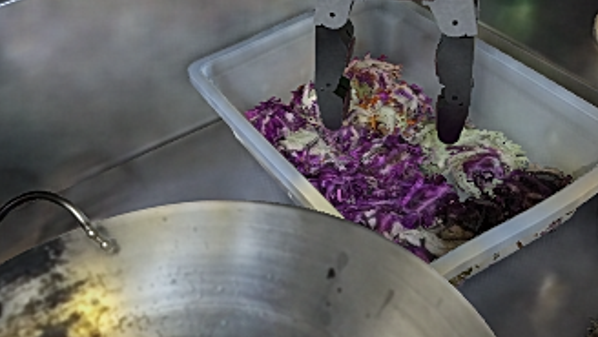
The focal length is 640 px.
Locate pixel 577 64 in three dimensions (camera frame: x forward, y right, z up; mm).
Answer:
(666, 277, 105)

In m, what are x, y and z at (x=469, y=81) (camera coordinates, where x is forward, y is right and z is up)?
(0.597, 0.154, 0.080)

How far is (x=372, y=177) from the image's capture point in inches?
26.93

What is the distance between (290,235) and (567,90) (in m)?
0.330

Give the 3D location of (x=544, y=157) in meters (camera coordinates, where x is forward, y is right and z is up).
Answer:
(0.686, 0.252, 0.012)

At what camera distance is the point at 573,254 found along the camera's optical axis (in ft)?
2.140

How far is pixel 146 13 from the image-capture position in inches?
27.45

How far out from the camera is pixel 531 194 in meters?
0.641

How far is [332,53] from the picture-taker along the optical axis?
61.4 centimetres

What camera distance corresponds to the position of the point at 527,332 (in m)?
0.594

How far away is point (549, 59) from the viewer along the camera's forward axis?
67.6cm

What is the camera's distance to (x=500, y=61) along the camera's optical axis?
698mm

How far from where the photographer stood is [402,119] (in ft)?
2.488
